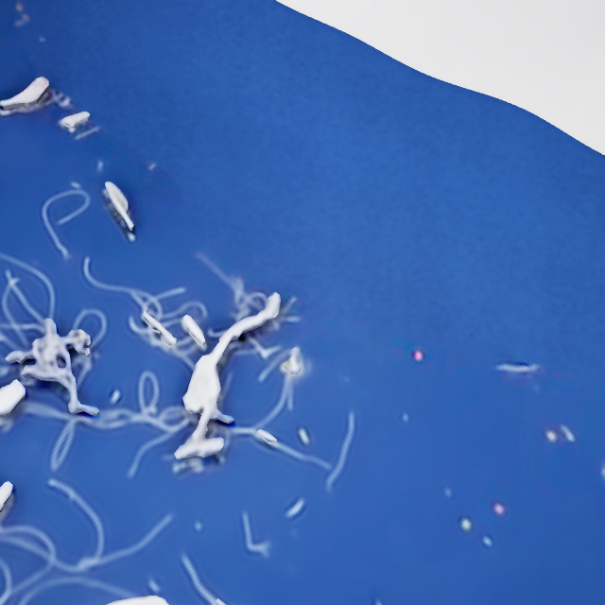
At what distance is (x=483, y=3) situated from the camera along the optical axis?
779mm

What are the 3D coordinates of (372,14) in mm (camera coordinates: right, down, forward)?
(45, -183, 771)

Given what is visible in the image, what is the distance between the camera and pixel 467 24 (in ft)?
2.534

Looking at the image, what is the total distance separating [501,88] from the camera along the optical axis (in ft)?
2.476

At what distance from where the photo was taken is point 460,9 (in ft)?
2.547

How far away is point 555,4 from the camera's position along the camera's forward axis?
780 mm

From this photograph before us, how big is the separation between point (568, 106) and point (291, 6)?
185 mm

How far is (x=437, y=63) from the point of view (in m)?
0.759

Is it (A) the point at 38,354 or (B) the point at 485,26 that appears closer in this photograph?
(A) the point at 38,354

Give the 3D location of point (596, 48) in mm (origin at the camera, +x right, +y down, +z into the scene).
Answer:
(186, -161, 769)

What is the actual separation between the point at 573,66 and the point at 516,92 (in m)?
0.042

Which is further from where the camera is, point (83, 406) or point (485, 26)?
point (485, 26)

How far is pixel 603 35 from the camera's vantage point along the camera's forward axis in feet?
2.536

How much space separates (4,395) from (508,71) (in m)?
0.364

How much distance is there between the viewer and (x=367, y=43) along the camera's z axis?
763 millimetres

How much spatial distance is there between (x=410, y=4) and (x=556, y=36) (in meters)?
0.095
